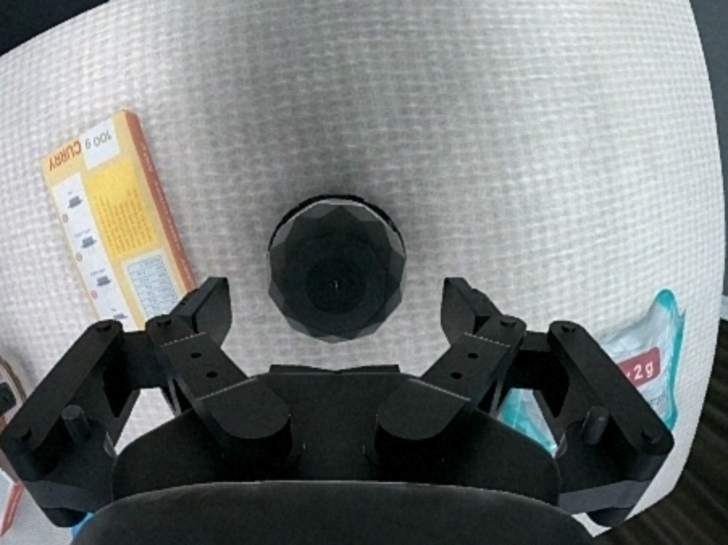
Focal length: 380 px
Input: The black faceted container near 315,286 closer than 1in to the fingertips?
Options: No | Yes
Output: Yes
Input: How far are the gripper fingertips from the spot at pixel 284,120?
Options: 5.0in | 8.5in
Output: 5.0in
Input: Is the spot at pixel 259,173 on the gripper's line, within 1in?
Options: Yes | No
Output: No
Input: Please give the horizontal and the vertical move that line up the jaws with the spot at pixel 383,153.
Options: 1.1in left and 2.0in down | 1.1in left and 2.0in up | 1.1in right and 2.0in down | 1.1in right and 2.0in up
Output: 1.1in right and 2.0in up
Input: At what distance from the camera does the spot at pixel 259,173 appear?
Options: 9.1in | 19.1in | 4.3in
Output: 9.1in
